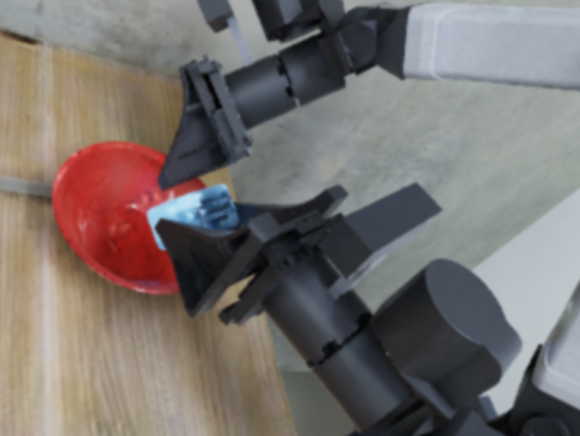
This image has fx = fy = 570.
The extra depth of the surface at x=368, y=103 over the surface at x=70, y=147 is 30.6 cm.
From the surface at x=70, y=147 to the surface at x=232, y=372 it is 27.6 cm.
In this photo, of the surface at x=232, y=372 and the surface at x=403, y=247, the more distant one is the surface at x=403, y=247.
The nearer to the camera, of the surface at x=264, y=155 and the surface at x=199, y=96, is the surface at x=199, y=96.
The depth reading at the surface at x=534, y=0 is 80.2 cm.
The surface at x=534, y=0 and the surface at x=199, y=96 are 53.6 cm apart.
